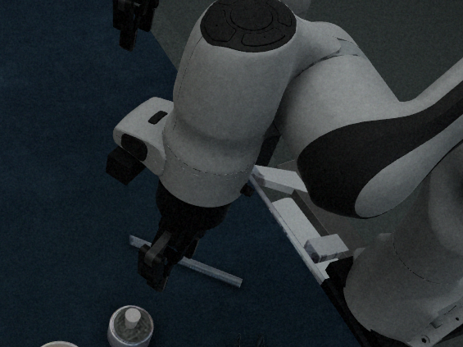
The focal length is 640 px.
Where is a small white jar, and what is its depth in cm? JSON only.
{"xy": [142, 334], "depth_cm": 86.1}
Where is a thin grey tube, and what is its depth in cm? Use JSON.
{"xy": [201, 267], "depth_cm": 97.0}
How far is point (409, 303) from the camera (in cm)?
89.8
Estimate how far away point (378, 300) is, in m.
0.927
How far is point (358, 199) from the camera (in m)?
0.485
